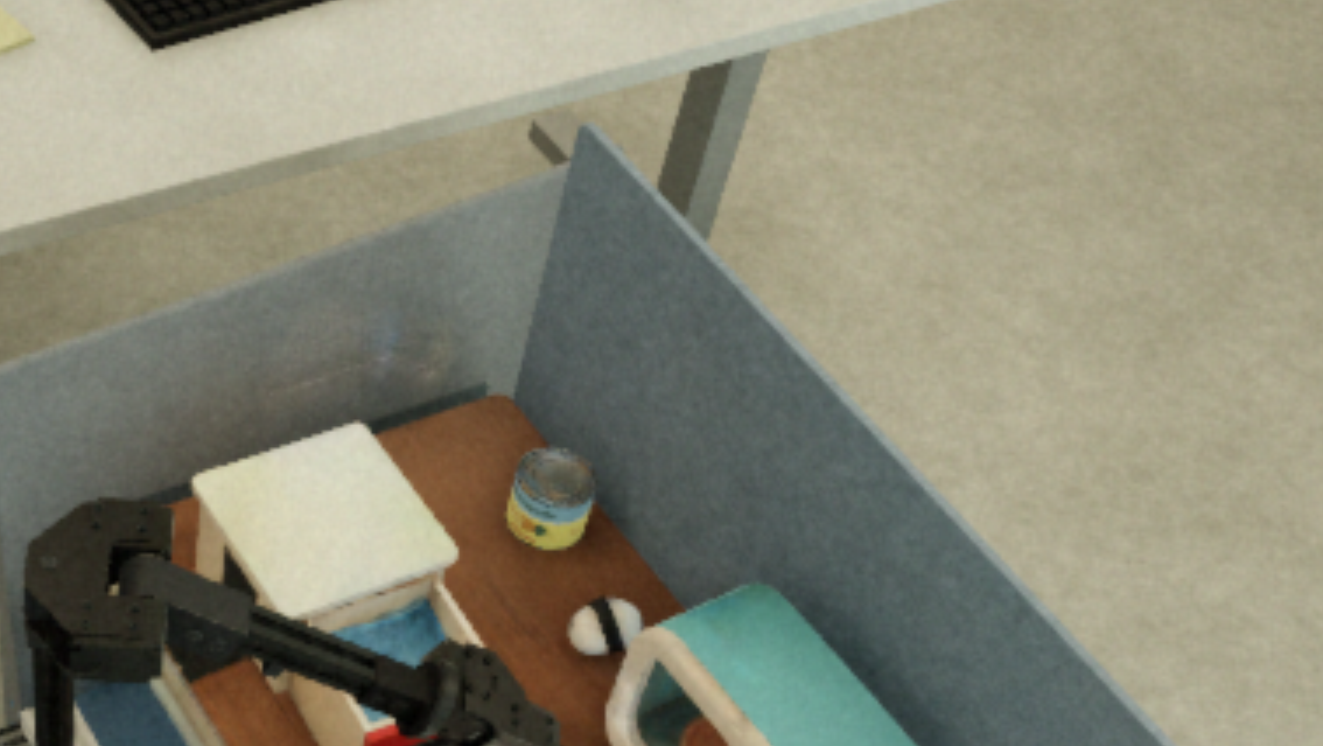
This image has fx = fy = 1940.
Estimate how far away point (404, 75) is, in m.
1.825
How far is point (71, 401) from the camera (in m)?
1.458
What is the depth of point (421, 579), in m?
1.411
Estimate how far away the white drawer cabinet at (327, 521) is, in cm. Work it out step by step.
True span ≈ 17.4 cm
Opposite edges: (196, 558), (416, 496)
Apparent span = sqrt((416 - 196)^2 + (558 - 496)^2) = 229 px
Depth = focal length * true span / apparent span = 1940 * 17.4 / 229 = 147.4 cm
